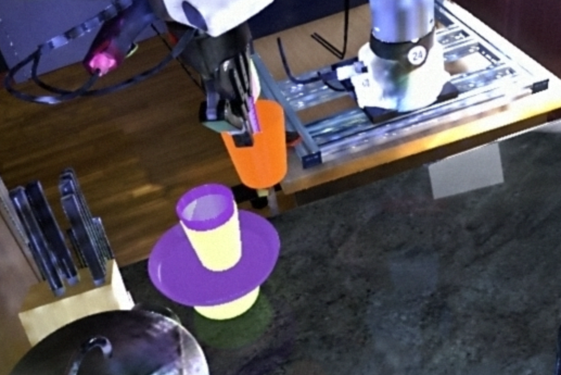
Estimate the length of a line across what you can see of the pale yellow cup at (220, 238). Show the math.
True size ≈ 6.5 cm
Edges: (194, 248), (239, 231)
Size in the image = √((239 − 194)² + (248 − 231)²) = 48 px
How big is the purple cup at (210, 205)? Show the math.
True size ≈ 7.7 cm
Edges: (181, 220), (232, 195)
Size in the image = √((232 − 181)² + (220 − 195)²) = 57 px
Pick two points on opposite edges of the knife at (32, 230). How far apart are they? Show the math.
True size ≈ 12.8 cm
Edges: (14, 189), (60, 295)
Size in the image = √((60 − 14)² + (295 − 189)²) = 116 px
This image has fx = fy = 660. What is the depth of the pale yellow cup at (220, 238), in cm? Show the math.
Distance from the camera = focal length × true size / size in the image = 660 × 6.5 / 48 = 89.4 cm
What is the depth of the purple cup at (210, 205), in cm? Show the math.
Distance from the camera = focal length × true size / size in the image = 660 × 7.7 / 57 = 89.2 cm
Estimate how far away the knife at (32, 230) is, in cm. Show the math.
Distance from the camera = focal length × true size / size in the image = 660 × 12.8 / 116 = 72.8 cm
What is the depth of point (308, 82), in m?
1.421
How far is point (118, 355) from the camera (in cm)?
48.9
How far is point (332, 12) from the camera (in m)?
1.746
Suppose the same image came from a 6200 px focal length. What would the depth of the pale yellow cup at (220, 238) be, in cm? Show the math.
Distance from the camera = focal length × true size / size in the image = 6200 × 6.5 / 48 = 839.6 cm
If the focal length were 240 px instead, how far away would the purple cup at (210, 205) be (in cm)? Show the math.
Distance from the camera = focal length × true size / size in the image = 240 × 7.7 / 57 = 32.4 cm
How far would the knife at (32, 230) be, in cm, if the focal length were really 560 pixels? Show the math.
Distance from the camera = focal length × true size / size in the image = 560 × 12.8 / 116 = 61.8 cm
